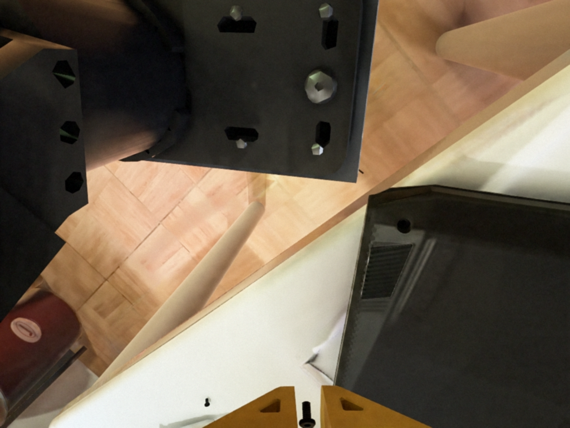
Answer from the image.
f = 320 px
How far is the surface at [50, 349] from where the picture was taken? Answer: 53.7 inches
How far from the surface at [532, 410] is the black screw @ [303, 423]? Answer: 5.5 inches
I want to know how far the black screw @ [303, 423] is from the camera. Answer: 3.4 inches
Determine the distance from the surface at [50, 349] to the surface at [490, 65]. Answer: 68.9 inches
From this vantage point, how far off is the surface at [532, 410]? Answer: 6.1 inches
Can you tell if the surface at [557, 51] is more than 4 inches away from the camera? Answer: Yes
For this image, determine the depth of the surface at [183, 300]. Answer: 23.0 inches
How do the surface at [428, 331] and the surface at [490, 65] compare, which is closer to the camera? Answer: The surface at [428, 331]
